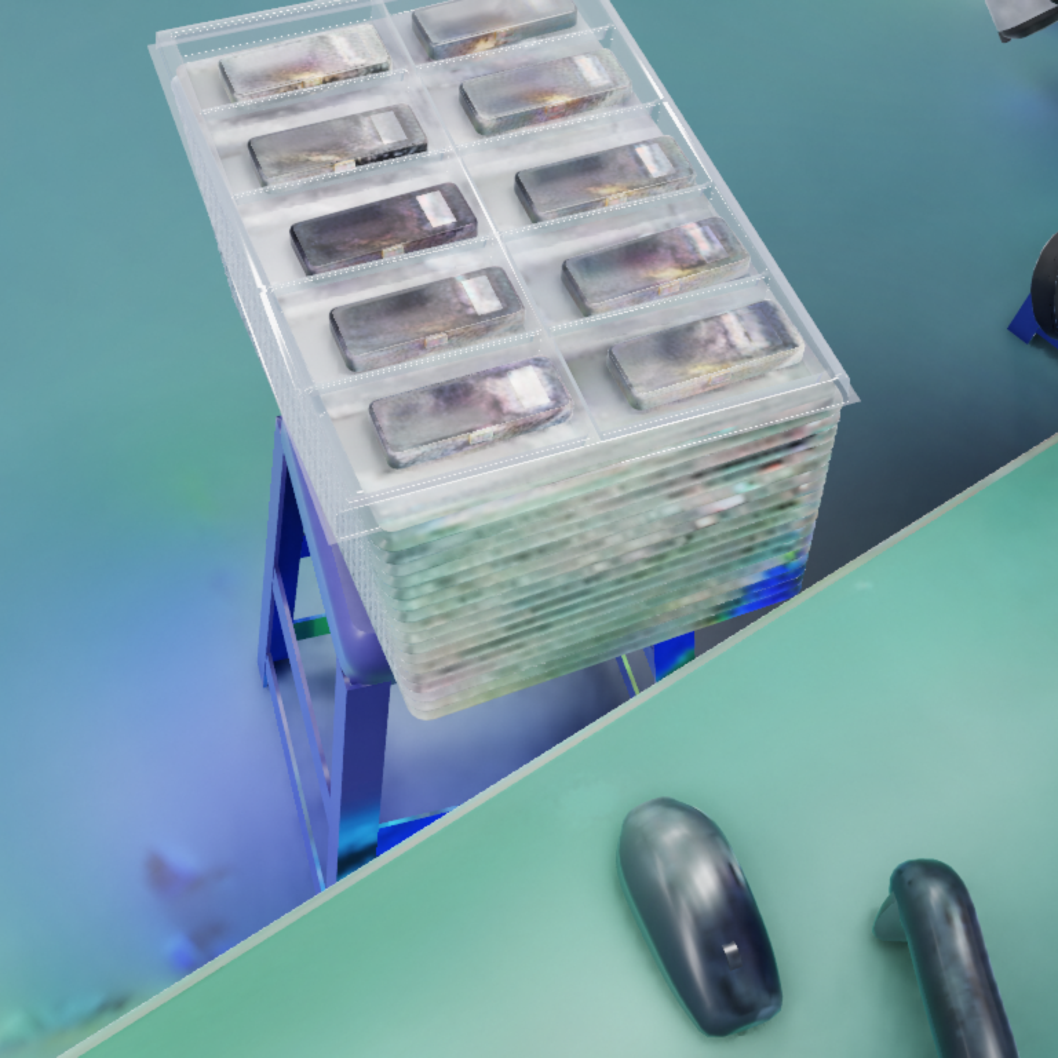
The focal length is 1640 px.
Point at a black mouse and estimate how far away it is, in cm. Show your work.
Location: (682, 930)
Edge pixels: (647, 802), (748, 1028)
Span in pixels = √((748 − 647)² + (1028 − 802)²) = 248 px
Real span ≈ 11.3 cm
Distance = focal length × real span ÷ span in pixels = 1640 × 11.3 ÷ 248 = 74.7 cm
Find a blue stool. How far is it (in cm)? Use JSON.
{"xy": [364, 779], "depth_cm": 127.4}
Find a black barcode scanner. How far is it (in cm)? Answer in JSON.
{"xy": [933, 919], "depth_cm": 71.3}
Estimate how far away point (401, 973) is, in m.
0.755
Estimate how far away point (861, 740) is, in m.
0.832
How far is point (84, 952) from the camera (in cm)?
152.3
